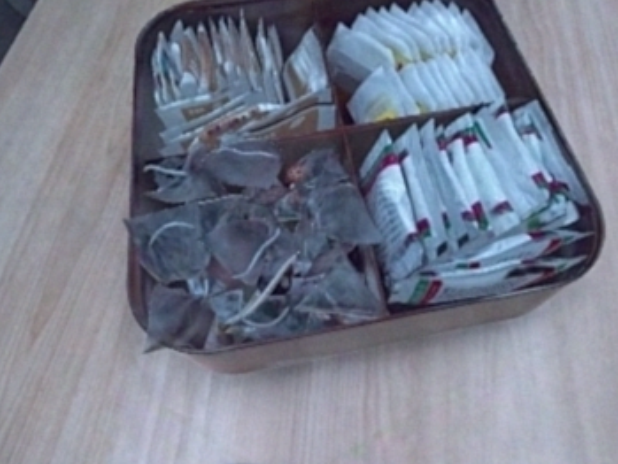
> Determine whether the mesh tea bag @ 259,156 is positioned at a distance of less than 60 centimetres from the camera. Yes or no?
yes
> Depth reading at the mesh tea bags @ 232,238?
about 22.3 centimetres
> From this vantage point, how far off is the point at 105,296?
about 28.8 centimetres
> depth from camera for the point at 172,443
about 24.2 centimetres
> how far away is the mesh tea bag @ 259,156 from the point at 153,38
about 14.1 centimetres
